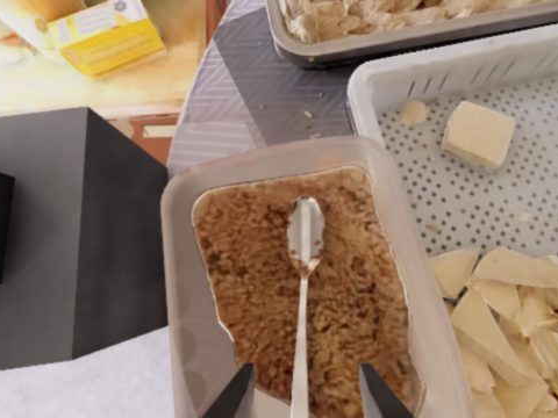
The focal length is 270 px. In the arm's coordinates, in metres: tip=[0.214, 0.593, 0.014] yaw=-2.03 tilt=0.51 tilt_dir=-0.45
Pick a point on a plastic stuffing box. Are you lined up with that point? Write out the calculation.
Plastic stuffing box: pixel (215, 361)
Going straight down, the gripper lands at: (306, 330)
Gap right in the picture ≈ -0.060 m
Gap up in the picture ≈ -0.015 m
Picture right, in the arm's axes = (cos(yaw), sin(yaw)) = (cos(-2.03), sin(-2.03)) = (-0.443, -0.896)
Picture up, in the arm's axes = (-sin(yaw), cos(yaw)) = (0.896, -0.443)
Move = gap right × picture right + gap up × picture up = -0.060 × (-0.443, -0.896) + (-0.015) × (0.896, -0.443) = (0.013, 0.060) m
Goal = tip + move = (0.214, 0.593) + (0.013, 0.060) = (0.227, 0.653) m
Length of the move = √(0.013² + 0.060²) = 0.061 m
Lined up (within 0.02 m)? 0.061 ≥ 0.02, so no
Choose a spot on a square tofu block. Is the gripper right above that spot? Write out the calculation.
Square tofu block: pixel (487, 138)
Going straight down, the gripper lands at: (306, 330)
Gap right in the picture ≈ 0.159 m
Gap up in the picture ≈ 0.157 m
Picture right, in the arm's axes = (cos(yaw), sin(yaw)) = (cos(-2.03), sin(-2.03)) = (-0.443, -0.896)
Picture up, in the arm's axes = (-sin(yaw), cos(yaw)) = (0.896, -0.443)
Move = gap right × picture right + gap up × picture up = 0.159 × (-0.443, -0.896) + 0.157 × (0.896, -0.443) = (0.070, -0.212) m
Goal = tip + move = (0.214, 0.593) + (0.070, -0.212) = (0.284, 0.381) m
Length of the move = √(0.070² + (-0.212)²) = 0.223 m
Lined up (within 0.02 m)? 0.223 ≥ 0.02, so no
